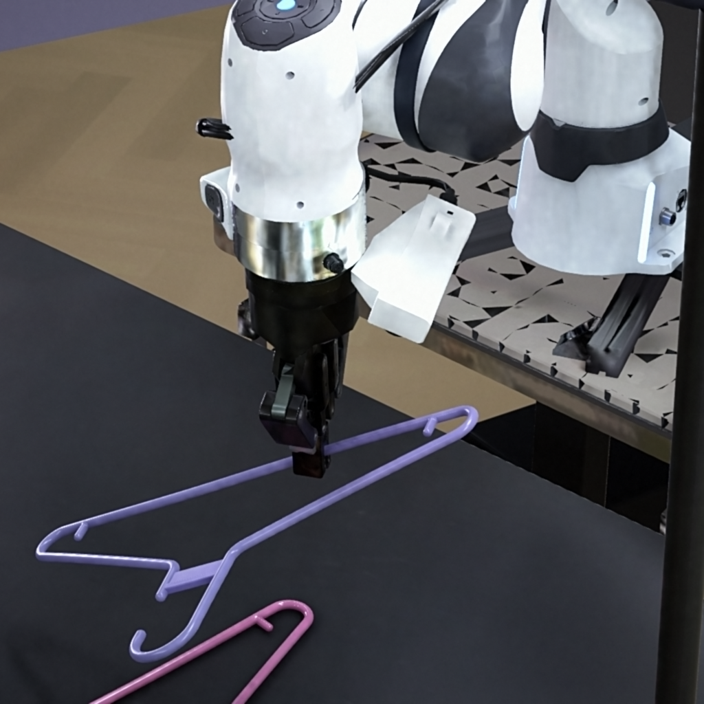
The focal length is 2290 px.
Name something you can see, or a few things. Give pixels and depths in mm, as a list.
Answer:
- purple hanger [188, 581]: 1539 mm
- pink hanger [164, 668]: 1704 mm

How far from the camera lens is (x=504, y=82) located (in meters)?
1.435

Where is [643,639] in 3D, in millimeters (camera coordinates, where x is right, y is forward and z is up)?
(221, 1740, -218)

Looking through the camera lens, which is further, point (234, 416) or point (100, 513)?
point (234, 416)

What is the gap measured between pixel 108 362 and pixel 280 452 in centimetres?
21.6

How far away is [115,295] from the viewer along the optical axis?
2.185m

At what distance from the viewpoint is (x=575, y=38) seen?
1975 mm

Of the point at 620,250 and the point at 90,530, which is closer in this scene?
the point at 90,530

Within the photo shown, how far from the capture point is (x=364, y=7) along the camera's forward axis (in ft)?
4.830

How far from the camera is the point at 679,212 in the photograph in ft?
6.957

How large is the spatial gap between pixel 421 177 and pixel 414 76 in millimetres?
153

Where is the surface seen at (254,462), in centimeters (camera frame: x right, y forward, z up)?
(-8.3, 194.5, -9.4)

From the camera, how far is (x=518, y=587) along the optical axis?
179.6 centimetres

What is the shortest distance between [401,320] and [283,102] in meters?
0.159

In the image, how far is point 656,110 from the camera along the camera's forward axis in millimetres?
2043

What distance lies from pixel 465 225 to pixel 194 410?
54.3 centimetres

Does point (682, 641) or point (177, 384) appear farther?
point (177, 384)

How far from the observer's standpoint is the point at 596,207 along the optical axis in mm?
2049
